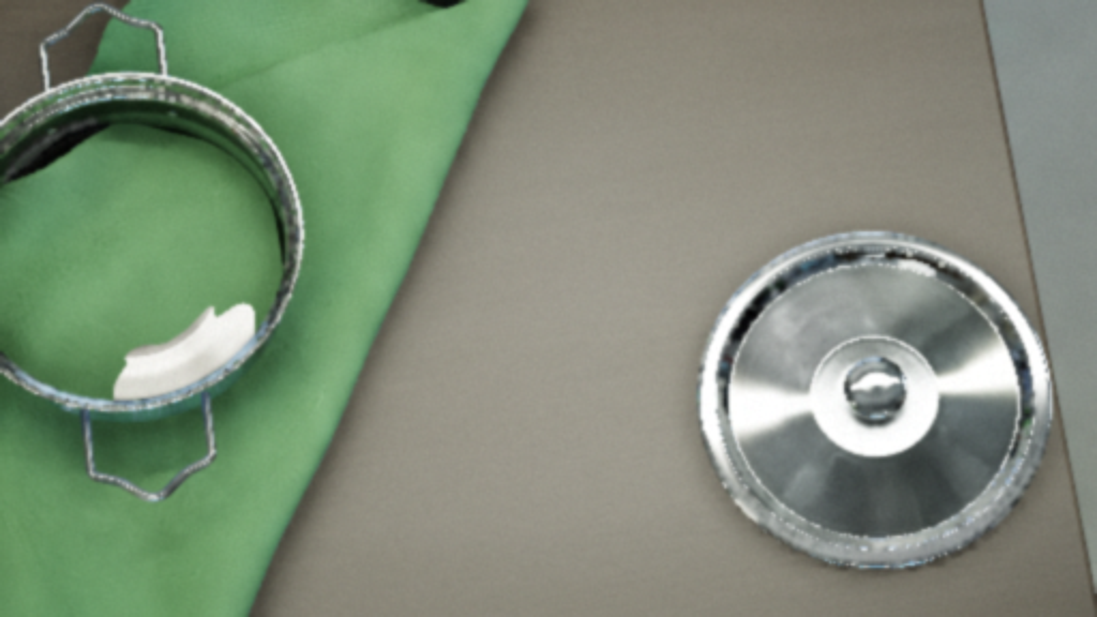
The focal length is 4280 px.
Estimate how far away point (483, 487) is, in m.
1.19
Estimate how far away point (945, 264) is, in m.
1.20
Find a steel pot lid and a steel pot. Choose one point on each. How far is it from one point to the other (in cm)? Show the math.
Steel pot lid: at (881, 459), depth: about 118.4 cm
Steel pot: at (221, 125), depth: about 119.4 cm
Offset across the image: about 20.5 cm
Depth offset = 119.4 - 118.4 = 1.0 cm
Distance = sqrt(offset across the image^2 + depth offset^2) = sqrt(20.5^2 + 1.0^2) = 20.5 cm
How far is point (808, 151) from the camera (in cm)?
121.9
